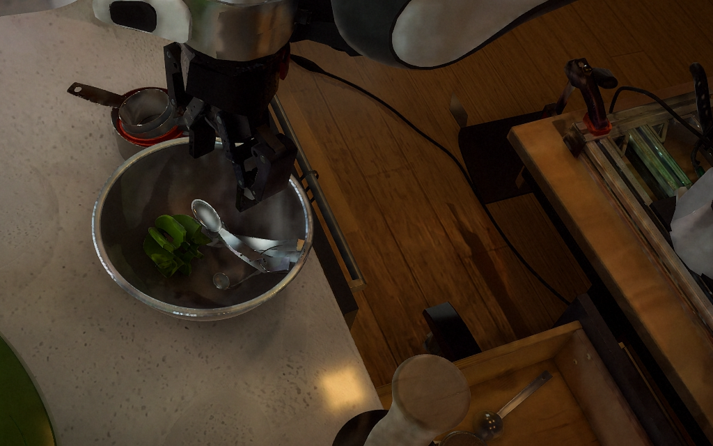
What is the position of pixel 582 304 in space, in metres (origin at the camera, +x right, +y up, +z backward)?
(0.308, -0.111, -1.095)

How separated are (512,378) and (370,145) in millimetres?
1103

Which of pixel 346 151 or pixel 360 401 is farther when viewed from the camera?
pixel 346 151

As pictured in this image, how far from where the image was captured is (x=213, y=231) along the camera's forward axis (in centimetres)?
77.0

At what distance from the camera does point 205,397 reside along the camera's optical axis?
72.2cm

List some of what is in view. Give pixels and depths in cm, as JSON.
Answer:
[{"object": "small measuring cup", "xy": [149, 116], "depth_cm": 85.9}, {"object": "wooden pounder", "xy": [434, 385], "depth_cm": 45.3}, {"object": "measuring spoons", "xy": [283, 256], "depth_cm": 74.3}, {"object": "silver scoop", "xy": [487, 425], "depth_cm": 107.2}]

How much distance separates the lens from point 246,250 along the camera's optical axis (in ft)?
2.432

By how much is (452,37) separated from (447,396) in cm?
19.7

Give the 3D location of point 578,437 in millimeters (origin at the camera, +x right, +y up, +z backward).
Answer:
(305, -295, -1107)

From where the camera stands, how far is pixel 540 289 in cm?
197.9

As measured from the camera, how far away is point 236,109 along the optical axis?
1.874 feet

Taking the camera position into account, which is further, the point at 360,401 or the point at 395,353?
the point at 395,353

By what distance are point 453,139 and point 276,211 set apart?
4.791 ft

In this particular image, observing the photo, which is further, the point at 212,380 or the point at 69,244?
the point at 69,244

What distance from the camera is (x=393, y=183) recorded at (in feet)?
6.838

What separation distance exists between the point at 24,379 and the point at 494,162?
1805 mm

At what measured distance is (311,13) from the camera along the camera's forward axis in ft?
1.772

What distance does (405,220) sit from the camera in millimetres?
2024
